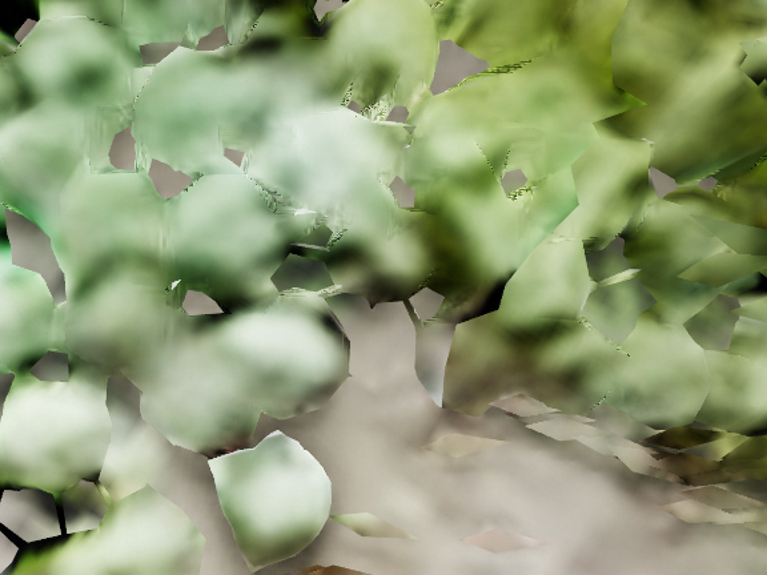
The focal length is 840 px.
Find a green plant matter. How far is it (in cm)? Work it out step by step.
Position in the image: (256, 495)
Edges: (254, 447), (300, 550)
Span in pixels = sqrt((300 - 254)**2 + (550 - 447)**2) = 113 px
Real span ~ 1.1 cm
Depth = focal length * real span / span in pixels = 840 * 1.1 / 113 = 8.2 cm
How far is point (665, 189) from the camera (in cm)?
9.6
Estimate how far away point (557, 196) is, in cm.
9.1
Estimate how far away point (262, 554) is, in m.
0.083
